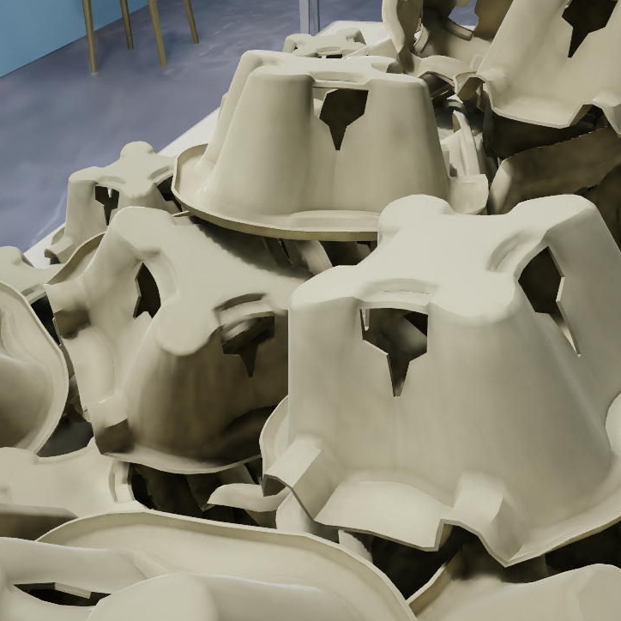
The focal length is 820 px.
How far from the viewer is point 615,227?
1.256 feet

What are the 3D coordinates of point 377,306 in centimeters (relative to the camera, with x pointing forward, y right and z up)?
(19.4, 1.6, 0.1)

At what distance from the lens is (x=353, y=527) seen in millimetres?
192

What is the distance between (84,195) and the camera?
0.477m

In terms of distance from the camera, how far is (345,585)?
15.9cm

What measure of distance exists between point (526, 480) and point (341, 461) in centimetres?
4.9

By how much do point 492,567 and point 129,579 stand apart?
7.6cm

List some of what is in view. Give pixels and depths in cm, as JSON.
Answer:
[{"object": "pulp cup carrier", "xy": [541, 467], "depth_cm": 17.3}]

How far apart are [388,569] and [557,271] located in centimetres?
10.5

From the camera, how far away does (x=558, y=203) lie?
203 mm

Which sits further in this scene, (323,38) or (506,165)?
(323,38)

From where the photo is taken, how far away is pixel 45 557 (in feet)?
0.486

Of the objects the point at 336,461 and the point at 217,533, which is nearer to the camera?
the point at 217,533

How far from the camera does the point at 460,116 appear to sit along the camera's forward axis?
13.57 inches

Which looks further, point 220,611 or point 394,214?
point 394,214

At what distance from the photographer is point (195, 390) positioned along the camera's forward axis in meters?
0.265

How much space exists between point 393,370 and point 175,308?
0.341ft

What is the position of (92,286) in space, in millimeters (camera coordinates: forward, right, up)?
(293, -78, 9)
